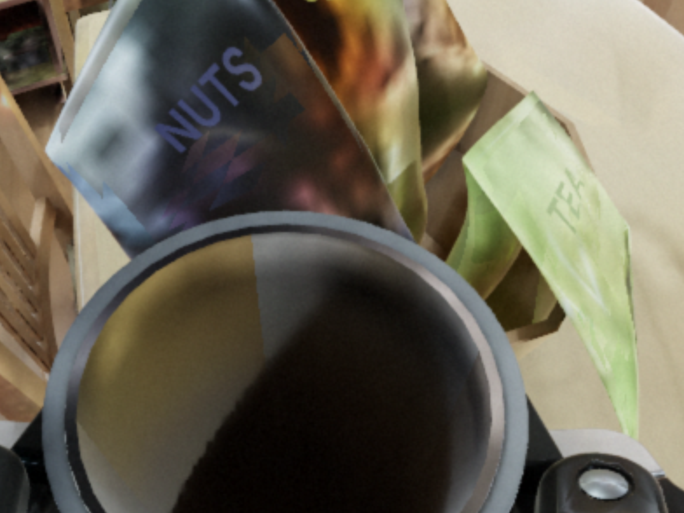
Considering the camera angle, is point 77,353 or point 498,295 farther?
point 498,295

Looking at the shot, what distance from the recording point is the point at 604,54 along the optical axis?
0.632m

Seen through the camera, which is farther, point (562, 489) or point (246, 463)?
point (246, 463)

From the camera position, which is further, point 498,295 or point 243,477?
point 498,295

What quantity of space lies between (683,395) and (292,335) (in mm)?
374

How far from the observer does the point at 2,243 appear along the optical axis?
2.061 feet

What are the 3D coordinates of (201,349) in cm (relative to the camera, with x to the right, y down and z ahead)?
(-1.8, 1.2, 7.8)

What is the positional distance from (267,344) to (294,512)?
8.6 cm

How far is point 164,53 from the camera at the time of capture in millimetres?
159

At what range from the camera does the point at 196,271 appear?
67 millimetres

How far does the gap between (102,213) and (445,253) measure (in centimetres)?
28.0

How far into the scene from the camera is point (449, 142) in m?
0.402

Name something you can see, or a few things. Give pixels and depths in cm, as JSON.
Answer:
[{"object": "light green packet", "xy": [548, 217], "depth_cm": 23.4}, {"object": "paper towel roll", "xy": [281, 407], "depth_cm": 10.0}]

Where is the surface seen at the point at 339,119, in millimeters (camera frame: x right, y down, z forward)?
(-1, -44, 193)

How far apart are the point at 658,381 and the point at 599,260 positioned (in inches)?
7.48

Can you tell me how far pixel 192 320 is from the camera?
72 mm

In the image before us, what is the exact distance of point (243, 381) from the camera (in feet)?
0.294

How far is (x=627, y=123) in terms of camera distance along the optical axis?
1.798 ft
